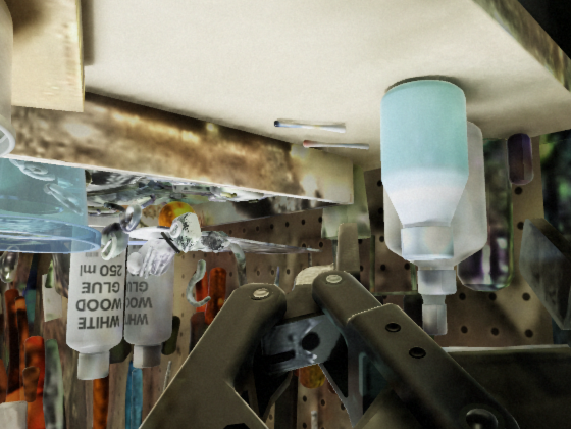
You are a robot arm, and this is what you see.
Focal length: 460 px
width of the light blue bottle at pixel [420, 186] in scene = 3.9 centimeters
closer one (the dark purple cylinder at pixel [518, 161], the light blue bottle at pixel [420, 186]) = The light blue bottle
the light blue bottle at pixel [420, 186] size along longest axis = 6.4 centimeters
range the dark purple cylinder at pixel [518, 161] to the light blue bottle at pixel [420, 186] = 11.1 centimeters
